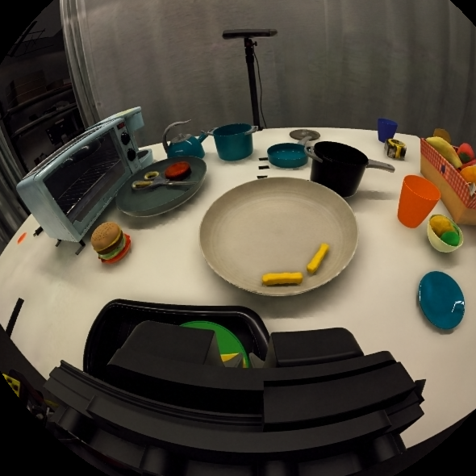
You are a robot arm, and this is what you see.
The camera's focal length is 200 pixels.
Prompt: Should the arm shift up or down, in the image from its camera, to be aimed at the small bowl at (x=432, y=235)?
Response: Up

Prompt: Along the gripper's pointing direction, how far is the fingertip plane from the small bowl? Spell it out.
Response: Five inches

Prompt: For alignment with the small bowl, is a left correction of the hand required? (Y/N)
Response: N

